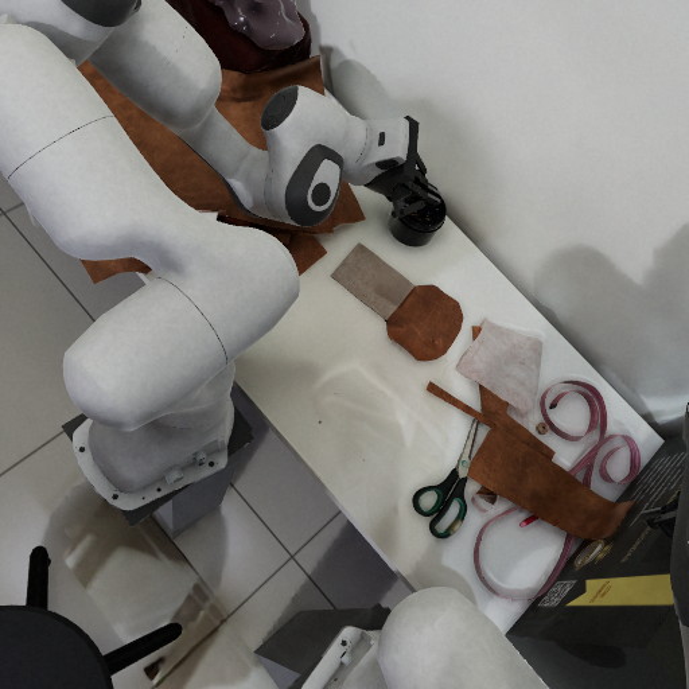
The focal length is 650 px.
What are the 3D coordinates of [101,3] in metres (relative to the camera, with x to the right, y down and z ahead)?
(-0.211, -0.297, 0.567)

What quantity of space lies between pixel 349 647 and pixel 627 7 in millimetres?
868

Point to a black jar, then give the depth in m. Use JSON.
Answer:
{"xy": [403, 229], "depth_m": 1.118}

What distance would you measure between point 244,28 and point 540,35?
0.473 meters

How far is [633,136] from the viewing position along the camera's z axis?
848 millimetres

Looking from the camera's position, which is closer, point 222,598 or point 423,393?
point 423,393

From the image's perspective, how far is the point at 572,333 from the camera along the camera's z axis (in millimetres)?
1143

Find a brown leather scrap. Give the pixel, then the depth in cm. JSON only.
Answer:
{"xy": [512, 459], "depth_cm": 103.6}

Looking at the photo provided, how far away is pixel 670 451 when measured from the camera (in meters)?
1.065

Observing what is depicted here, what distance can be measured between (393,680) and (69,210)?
18.97 inches

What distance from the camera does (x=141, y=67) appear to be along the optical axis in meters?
0.701

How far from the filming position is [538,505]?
1007 mm

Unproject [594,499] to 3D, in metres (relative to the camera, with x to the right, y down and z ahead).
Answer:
(0.395, 0.246, 1.031)

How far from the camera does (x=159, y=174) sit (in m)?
1.052

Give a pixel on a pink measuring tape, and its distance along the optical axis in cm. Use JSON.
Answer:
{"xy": [588, 456], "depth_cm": 106.6}

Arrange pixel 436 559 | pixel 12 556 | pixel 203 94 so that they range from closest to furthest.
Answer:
pixel 203 94, pixel 436 559, pixel 12 556

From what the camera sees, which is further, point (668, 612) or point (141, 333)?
point (668, 612)

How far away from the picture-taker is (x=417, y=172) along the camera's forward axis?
104.6 centimetres

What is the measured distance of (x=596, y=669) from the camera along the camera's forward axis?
2.521 feet

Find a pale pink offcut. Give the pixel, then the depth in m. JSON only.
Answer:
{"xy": [490, 366], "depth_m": 1.091}

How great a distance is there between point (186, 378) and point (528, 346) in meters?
0.705
